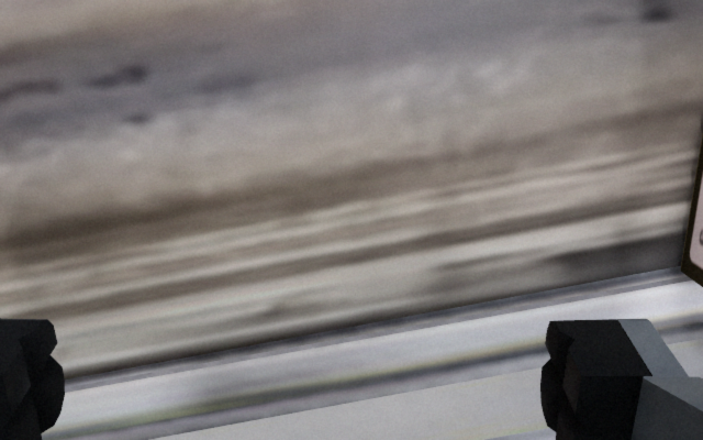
How much should the end effector move right or left, up or down, and forward or back to get to the spot at pixel (241, 61)?
Estimate: 2.7 cm to the left, 1.9 cm up and 13.1 cm forward.

Tell me the sideways offset of the spot at pixel (367, 388) relative to the end effector.
1.4 cm to the right, approximately.

How much more must the gripper move forward for its fingers to be level with the spot at pixel (570, 17)?
Estimated 13.4 cm.

Need to align with the spot at pixel (570, 17): what's my horizontal and vertical correction?
Just 7.6 cm to the right and 3.2 cm up.

In the hand cam, gripper up or down to aim squarely at the spot at pixel (367, 388)?
Camera frame says down.

How far into the scene is the spot at pixel (367, 388), counting from the camera?
The camera is 26.3 cm from the spot at pixel (367, 388).

